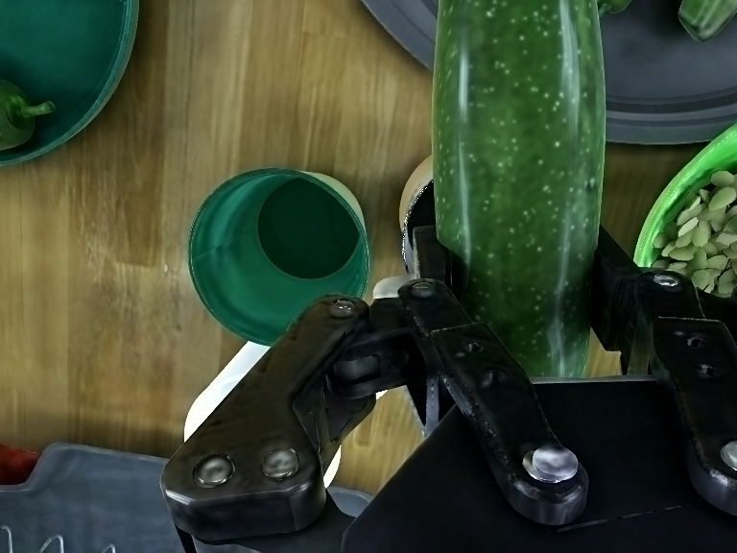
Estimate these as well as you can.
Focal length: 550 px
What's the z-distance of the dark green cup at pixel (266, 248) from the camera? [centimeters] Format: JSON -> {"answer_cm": 29.9}
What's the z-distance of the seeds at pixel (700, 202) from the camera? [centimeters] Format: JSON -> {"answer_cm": 27.4}
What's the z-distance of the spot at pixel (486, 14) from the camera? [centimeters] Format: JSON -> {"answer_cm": 12.8}
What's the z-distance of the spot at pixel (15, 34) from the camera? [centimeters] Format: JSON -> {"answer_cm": 28.8}
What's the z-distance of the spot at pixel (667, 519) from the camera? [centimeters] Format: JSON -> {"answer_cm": 7.4}
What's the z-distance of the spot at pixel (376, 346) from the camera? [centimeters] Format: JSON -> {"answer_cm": 12.2}
